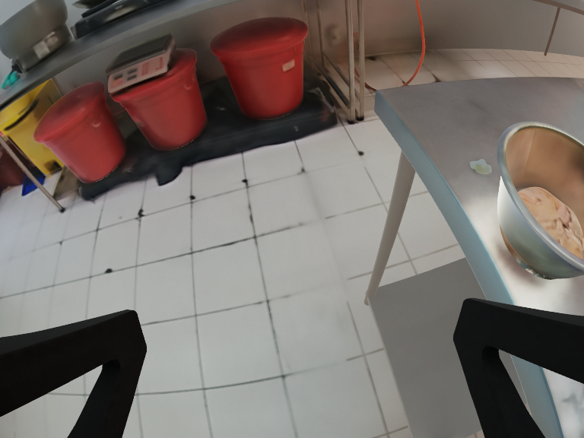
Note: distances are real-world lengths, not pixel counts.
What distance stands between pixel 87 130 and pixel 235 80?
821 mm

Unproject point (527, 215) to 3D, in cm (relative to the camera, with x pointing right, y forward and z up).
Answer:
(17.4, 17.5, 0.3)

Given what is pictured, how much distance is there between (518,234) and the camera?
0.671 feet

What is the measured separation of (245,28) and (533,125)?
1431 mm

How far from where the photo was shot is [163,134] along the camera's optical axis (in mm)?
1437

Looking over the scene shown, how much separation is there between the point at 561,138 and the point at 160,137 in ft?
5.28

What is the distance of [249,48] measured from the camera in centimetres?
118.6

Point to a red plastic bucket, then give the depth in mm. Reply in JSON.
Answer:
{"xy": [277, 55], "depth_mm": 1231}

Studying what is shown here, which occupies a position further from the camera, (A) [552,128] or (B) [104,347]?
(A) [552,128]

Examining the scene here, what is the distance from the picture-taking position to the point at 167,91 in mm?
1242

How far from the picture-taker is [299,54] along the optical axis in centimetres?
134.2

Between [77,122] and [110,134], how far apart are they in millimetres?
261

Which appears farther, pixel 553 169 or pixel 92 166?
pixel 92 166

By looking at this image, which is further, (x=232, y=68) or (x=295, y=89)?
(x=295, y=89)

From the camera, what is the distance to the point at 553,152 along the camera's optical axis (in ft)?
0.78

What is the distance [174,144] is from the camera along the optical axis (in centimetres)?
150.9

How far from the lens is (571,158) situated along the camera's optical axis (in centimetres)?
22.6

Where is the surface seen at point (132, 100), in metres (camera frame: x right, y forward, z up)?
(-0.742, 1.190, 0.551)
